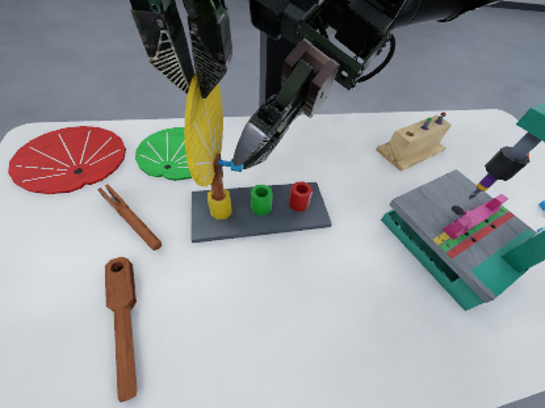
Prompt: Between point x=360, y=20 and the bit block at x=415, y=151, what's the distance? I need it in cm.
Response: 29.7 centimeters

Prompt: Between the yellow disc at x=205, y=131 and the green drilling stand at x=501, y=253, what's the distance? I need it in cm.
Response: 42.0 centimeters

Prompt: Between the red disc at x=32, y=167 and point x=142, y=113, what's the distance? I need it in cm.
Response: 160.8 centimeters

